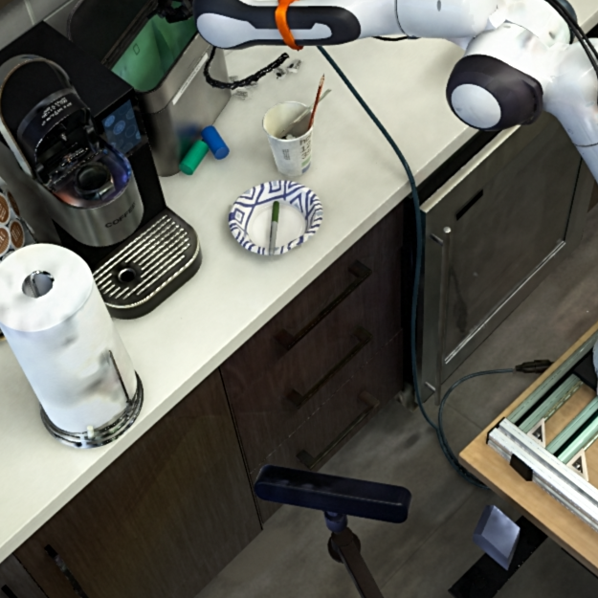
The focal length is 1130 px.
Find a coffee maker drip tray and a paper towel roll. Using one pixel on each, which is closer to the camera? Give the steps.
Coffee maker drip tray: pixel (176, 257), depth ≈ 186.6 cm
Paper towel roll: pixel (56, 346), depth ≈ 151.9 cm
Depths: 151.9 < 186.6
Closer: paper towel roll
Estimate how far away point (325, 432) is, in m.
2.406
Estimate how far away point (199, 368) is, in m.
1.797
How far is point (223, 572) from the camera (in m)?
2.513
